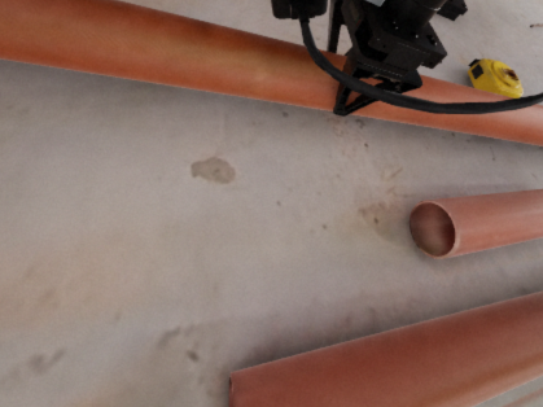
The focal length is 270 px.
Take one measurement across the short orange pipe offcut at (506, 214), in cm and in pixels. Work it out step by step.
Real size ~ 5.7 cm
Opposite edges: (504, 192), (509, 244)
Size in the image = sqrt((509 - 504)**2 + (244 - 192)**2) = 52 px
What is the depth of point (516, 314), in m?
0.23
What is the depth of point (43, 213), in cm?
19.0
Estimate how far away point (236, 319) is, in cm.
20.0
